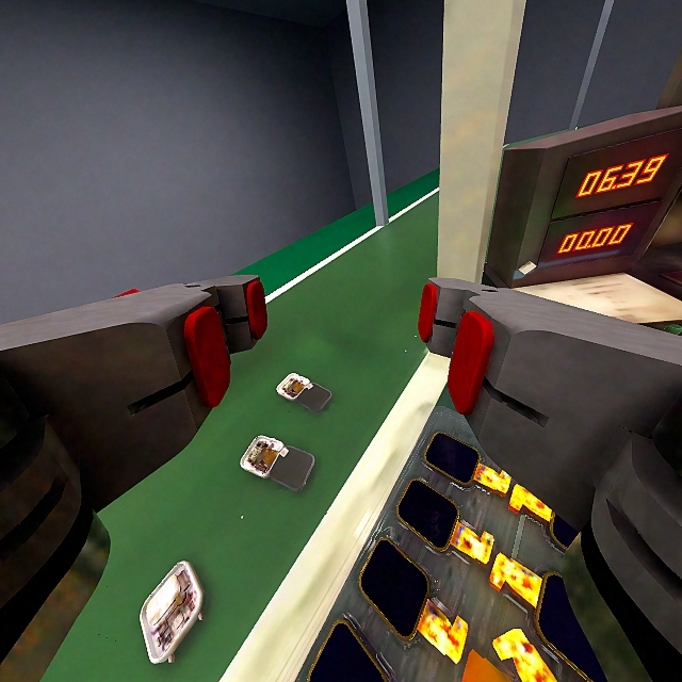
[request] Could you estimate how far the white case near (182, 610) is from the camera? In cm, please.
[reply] Looks like 16.5 centimetres.
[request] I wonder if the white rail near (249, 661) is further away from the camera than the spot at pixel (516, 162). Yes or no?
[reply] no
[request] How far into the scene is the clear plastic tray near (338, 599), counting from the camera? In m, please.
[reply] The depth is 0.146 metres.
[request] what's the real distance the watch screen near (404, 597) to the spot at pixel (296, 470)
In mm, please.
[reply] Just about 123 millimetres.
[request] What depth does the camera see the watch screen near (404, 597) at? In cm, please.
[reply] That's 14.0 centimetres.
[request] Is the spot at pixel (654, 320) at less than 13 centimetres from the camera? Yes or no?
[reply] no
